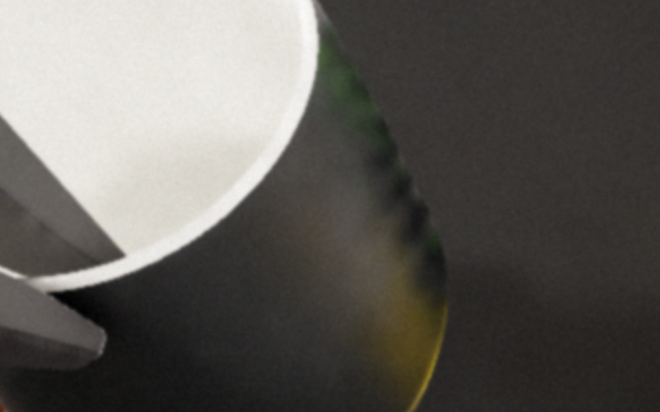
The spot at (290, 375) is at a depth of 29.0 centimeters.
The straight-line distance between the spot at (290, 375) and the spot at (294, 407) is 0.9 centimeters.
The camera sees the spot at (294, 407) at a depth of 29.6 centimeters.
Looking through the camera, the spot at (572, 383) is about 41.6 centimeters away.
